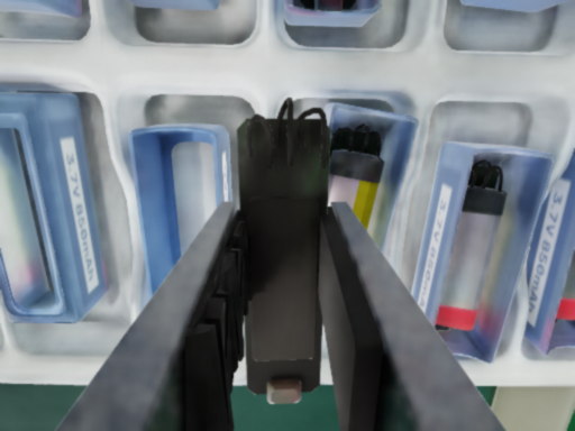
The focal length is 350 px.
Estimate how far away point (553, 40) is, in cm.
11.5
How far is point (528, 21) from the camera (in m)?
0.118
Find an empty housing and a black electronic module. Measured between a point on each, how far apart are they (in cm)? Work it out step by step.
Empty housing: pixel (85, 265), depth ~ 13.1 cm
Black electronic module: pixel (285, 173), depth ~ 7.3 cm
Offset across the image ~ 7.9 cm
Depth offset = 13.1 - 7.3 = 5.8 cm
Straight-line distance = sqrt(offset across the image**2 + depth offset**2) = sqrt(7.9**2 + 5.8**2) = 9.8 cm
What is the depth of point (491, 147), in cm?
11.3
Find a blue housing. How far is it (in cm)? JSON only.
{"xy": [153, 161], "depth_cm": 12.1}
